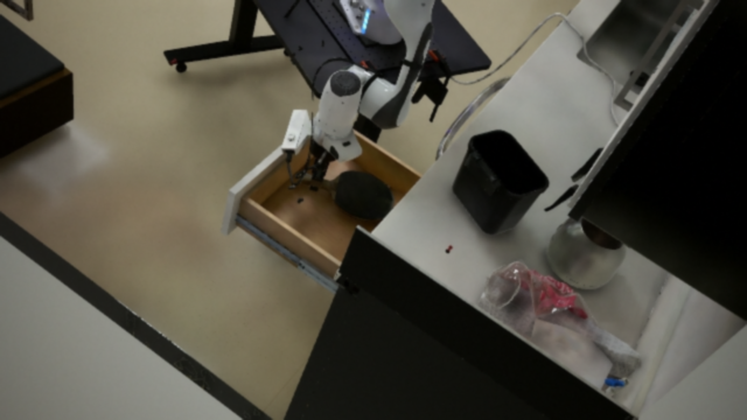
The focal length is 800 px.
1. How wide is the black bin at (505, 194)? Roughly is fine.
0.2 m
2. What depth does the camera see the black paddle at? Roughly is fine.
2.0 m
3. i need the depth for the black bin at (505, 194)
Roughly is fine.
1.7 m
